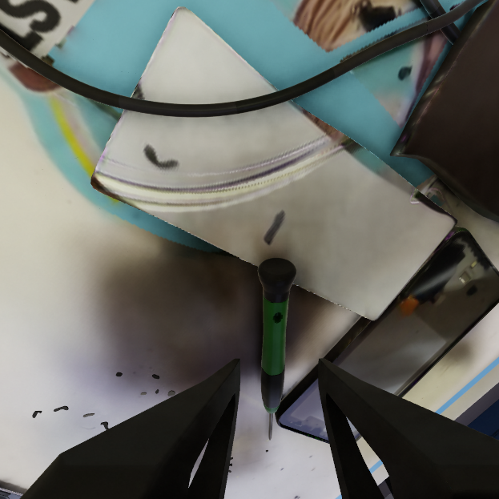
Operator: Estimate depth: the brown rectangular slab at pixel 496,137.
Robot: 0.106 meters.
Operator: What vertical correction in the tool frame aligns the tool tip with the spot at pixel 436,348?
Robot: 0.017 meters down.
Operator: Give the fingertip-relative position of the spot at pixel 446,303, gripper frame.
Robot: 0.108 meters right / 0.019 meters up / 0.037 meters forward.
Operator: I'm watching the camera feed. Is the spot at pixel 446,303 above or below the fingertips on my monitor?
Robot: Above.
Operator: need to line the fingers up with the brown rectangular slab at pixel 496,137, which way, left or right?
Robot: Right.
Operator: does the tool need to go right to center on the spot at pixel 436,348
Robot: Yep.
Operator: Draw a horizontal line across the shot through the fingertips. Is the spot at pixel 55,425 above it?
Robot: Nope.
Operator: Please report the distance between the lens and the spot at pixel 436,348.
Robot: 0.154 meters.
